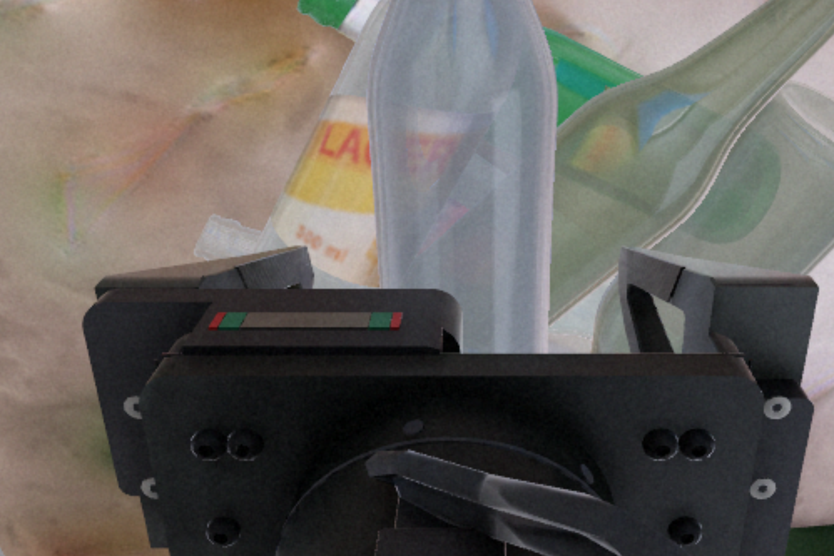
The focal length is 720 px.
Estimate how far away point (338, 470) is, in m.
0.109
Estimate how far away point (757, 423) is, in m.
0.119
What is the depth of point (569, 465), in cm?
11.2
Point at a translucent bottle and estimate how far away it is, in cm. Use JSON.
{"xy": [468, 15], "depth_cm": 23.3}
